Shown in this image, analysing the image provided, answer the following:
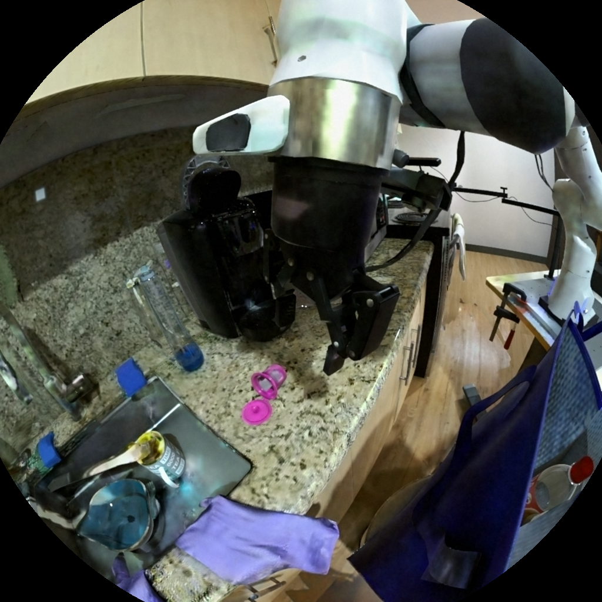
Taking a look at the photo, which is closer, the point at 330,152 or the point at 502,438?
the point at 330,152

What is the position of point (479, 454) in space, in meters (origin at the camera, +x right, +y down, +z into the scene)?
(0.195, 0.168, 0.163)

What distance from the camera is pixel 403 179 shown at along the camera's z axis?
0.150m

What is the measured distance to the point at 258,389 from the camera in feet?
1.204

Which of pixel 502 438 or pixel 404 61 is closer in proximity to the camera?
pixel 404 61

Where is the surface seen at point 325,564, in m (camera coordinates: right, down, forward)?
(0.032, 0.334, 0.157)

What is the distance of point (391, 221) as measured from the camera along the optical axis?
997mm

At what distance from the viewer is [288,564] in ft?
0.472

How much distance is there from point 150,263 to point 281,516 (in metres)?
0.456

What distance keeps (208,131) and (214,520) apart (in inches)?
14.99

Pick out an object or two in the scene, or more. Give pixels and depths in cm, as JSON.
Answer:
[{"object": "clear spray bottle", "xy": [153, 287], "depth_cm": 36.4}, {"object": "wooden spatula", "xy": [138, 450], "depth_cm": 30.6}, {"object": "blue bowl", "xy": [127, 493], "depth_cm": 28.1}, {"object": "black coffee maker", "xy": [202, 228], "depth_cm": 38.8}, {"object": "rubber glove", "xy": [251, 548], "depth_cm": 15.1}, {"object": "pink container", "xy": [258, 414], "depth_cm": 33.1}]

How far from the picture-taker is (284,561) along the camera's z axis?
0.476 ft

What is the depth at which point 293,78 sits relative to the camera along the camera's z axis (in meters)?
0.083

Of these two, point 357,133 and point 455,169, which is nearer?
point 357,133

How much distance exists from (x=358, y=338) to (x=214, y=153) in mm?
153

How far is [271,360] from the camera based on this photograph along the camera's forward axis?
442 mm

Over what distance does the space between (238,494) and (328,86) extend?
15.47 inches

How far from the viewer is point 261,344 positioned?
491 mm
